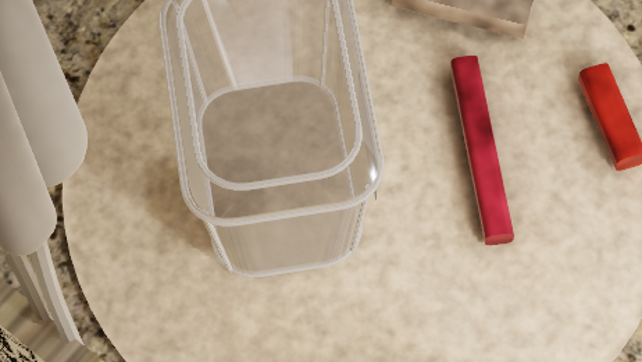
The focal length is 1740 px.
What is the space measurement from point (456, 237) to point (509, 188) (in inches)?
1.86

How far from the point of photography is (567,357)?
41.07 inches

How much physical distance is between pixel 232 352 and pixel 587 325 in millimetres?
214

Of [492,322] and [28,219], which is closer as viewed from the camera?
[28,219]

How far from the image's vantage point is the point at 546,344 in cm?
104.8

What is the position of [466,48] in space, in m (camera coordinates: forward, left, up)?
(1.132, -0.094, 0.086)

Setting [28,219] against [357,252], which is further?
[357,252]

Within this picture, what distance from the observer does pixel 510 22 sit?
1.116m

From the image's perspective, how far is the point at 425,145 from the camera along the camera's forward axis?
3.620 ft

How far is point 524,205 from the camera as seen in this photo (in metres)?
1.085

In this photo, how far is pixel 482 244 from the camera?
3.528ft

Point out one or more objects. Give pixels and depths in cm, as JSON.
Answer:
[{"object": "clear plastic container", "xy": [256, 34], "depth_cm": 98.7}, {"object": "short red bar", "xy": [612, 109], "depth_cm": 109.1}, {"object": "long crimson bar", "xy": [494, 184], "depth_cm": 107.3}]

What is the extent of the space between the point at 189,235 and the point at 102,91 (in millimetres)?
119

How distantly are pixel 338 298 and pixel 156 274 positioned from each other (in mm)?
113

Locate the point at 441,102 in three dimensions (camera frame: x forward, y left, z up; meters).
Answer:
(1.117, -0.077, 0.050)

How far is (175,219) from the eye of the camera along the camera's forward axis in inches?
42.73

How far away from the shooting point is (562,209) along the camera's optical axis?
1083mm
